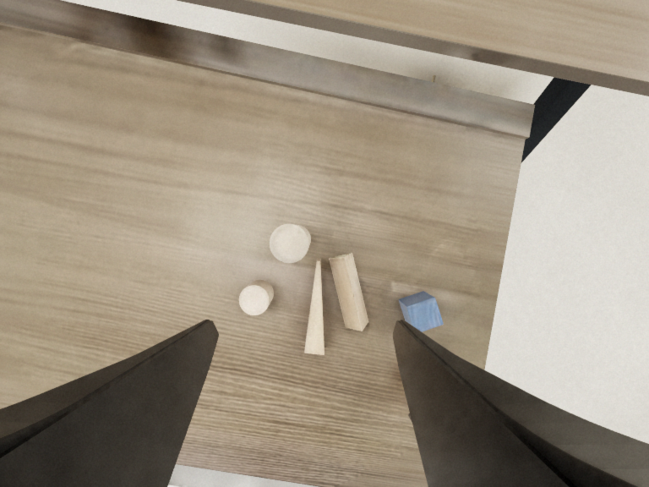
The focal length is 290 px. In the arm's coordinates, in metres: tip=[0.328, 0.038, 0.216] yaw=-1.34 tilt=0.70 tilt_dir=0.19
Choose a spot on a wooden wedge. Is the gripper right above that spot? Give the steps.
Wooden wedge: pixel (314, 324)
Where the gripper would land: (311, 267)
Gap right in the image ~ 0.003 m
Gap up in the image ~ -0.051 m
Image right, in the arm's axes = (cos(yaw), sin(yaw)) = (cos(-1.34), sin(-1.34)) = (0.229, -0.973)
Image up, in the arm's axes = (-sin(yaw), cos(yaw)) = (0.973, 0.229)
Move = gap right * image right + gap up * image up = 0.003 * (0.229, -0.973) + (-0.051) * (0.973, 0.229) = (-0.049, -0.015) m
New position = tip + move = (0.328, 0.038) + (-0.049, -0.015) = (0.279, 0.023) m
Distance to move = sqrt((-0.049)**2 + (-0.015)**2) = 0.051 m
Lined up (within 0.02 m)? 0.051 >= 0.02, so no
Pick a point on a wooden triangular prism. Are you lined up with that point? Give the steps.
Wooden triangular prism: pixel (346, 287)
Where the gripper would land: (311, 267)
Gap right in the image ~ 0.035 m
Gap up in the image ~ -0.017 m
Image right, in the arm's axes = (cos(yaw), sin(yaw)) = (cos(-1.34), sin(-1.34)) = (0.229, -0.973)
Image up, in the arm's axes = (-sin(yaw), cos(yaw)) = (0.973, 0.229)
Move = gap right * image right + gap up * image up = 0.035 * (0.229, -0.973) + (-0.017) * (0.973, 0.229) = (-0.009, -0.038) m
New position = tip + move = (0.328, 0.038) + (-0.009, -0.038) = (0.319, 0.000) m
Distance to move = sqrt((-0.009)**2 + (-0.038)**2) = 0.039 m
Lined up (within 0.02 m)? 0.039 >= 0.02, so no
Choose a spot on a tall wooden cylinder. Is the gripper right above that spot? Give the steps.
Tall wooden cylinder: pixel (288, 249)
Where the gripper would land: (311, 267)
Gap right in the image ~ -0.016 m
Gap up in the image ~ 0.025 m
Image right, in the arm's axes = (cos(yaw), sin(yaw)) = (cos(-1.34), sin(-1.34)) = (0.229, -0.973)
Image up, in the arm's axes = (-sin(yaw), cos(yaw)) = (0.973, 0.229)
Move = gap right * image right + gap up * image up = -0.016 * (0.229, -0.973) + 0.025 * (0.973, 0.229) = (0.021, 0.021) m
New position = tip + move = (0.328, 0.038) + (0.021, 0.021) = (0.349, 0.059) m
Distance to move = sqrt(0.021**2 + 0.021**2) = 0.030 m
Lined up (within 0.02 m)? 0.030 >= 0.02, so no
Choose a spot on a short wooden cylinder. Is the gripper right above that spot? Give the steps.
Short wooden cylinder: pixel (257, 305)
Where the gripper would land: (311, 267)
Gap right in the image ~ -0.051 m
Gap up in the image ~ -0.032 m
Image right, in the arm's axes = (cos(yaw), sin(yaw)) = (cos(-1.34), sin(-1.34)) = (0.229, -0.973)
Image up, in the arm's axes = (-sin(yaw), cos(yaw)) = (0.973, 0.229)
Move = gap right * image right + gap up * image up = -0.051 * (0.229, -0.973) + (-0.032) * (0.973, 0.229) = (-0.043, 0.042) m
New position = tip + move = (0.328, 0.038) + (-0.043, 0.042) = (0.285, 0.080) m
Distance to move = sqrt((-0.043)**2 + 0.042**2) = 0.060 m
Lined up (within 0.02 m)? 0.060 >= 0.02, so no
